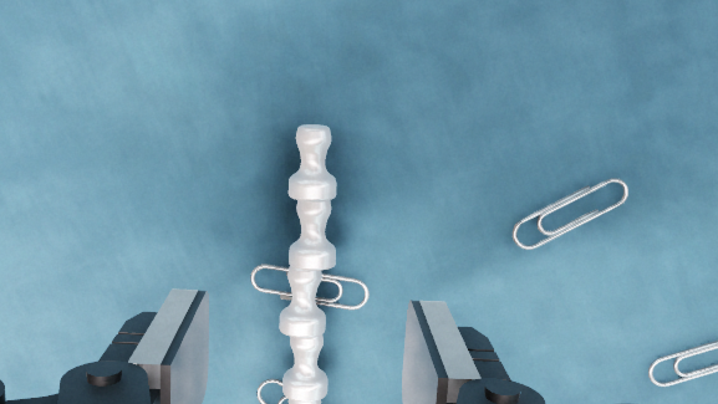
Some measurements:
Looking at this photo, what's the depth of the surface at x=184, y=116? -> 17.9 centimeters.
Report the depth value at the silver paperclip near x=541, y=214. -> 18.7 centimeters.
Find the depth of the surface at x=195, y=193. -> 18.3 centimeters.
